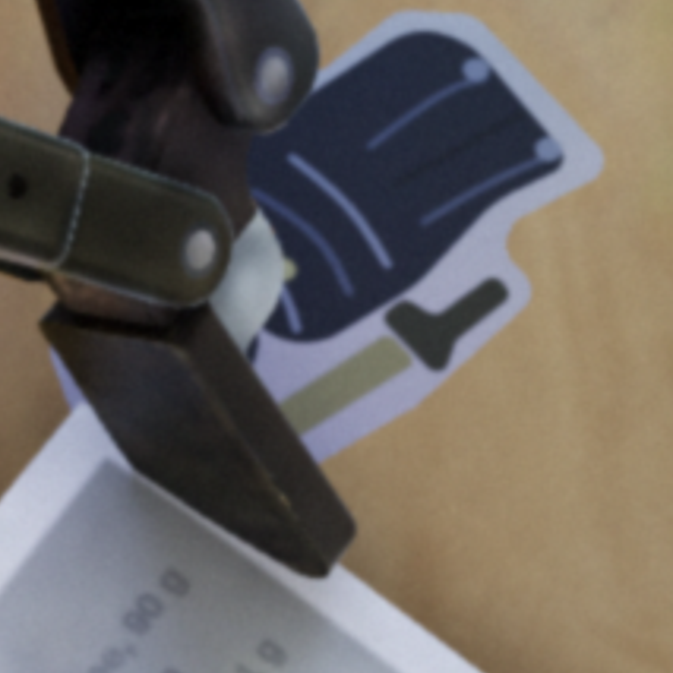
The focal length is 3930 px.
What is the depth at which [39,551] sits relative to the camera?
41.8cm

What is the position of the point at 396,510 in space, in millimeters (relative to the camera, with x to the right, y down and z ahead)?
(7, 20, 458)

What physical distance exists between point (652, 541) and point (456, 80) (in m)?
0.065

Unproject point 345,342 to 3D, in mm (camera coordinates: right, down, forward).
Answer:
(1, 1, 466)

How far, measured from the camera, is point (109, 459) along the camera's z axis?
424 millimetres

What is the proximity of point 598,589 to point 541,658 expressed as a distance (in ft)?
0.036

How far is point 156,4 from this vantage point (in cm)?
41.3

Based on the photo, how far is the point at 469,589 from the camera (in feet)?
1.489

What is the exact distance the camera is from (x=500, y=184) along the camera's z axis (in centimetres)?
47.7

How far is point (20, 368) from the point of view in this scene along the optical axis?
46.2 centimetres

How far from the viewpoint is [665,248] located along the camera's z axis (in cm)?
47.5

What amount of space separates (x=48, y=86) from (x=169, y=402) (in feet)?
0.272

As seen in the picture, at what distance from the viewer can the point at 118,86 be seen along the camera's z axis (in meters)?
0.402

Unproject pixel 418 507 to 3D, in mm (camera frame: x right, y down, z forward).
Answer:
(10, 20, 458)

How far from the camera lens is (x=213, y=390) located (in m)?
0.401

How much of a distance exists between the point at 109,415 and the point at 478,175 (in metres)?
0.078
